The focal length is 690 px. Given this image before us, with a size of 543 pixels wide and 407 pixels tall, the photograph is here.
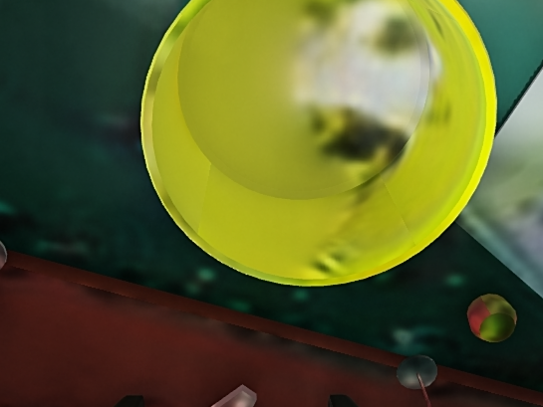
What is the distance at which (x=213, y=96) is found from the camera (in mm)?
101

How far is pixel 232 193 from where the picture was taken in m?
0.101

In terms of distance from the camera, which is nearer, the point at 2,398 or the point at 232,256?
the point at 232,256

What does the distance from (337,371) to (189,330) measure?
2.7 cm

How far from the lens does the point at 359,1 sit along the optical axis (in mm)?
96

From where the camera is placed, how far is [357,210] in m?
0.100

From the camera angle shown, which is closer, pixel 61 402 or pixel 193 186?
pixel 193 186

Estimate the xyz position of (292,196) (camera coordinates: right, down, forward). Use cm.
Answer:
(0.3, -0.1, 10.7)

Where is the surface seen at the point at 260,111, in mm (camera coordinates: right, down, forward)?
(-2, -13, 102)

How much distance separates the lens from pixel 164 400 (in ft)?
0.394

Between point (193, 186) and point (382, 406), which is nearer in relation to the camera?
point (193, 186)

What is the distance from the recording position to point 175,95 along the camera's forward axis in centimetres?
9.7

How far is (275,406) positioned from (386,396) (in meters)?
0.020

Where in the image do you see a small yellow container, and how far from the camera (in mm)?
(337, 96), 102 mm

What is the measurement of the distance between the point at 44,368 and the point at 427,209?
2.77 inches

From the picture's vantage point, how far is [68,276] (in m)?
0.111

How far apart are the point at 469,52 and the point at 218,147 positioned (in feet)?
0.133

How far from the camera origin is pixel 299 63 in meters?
0.099
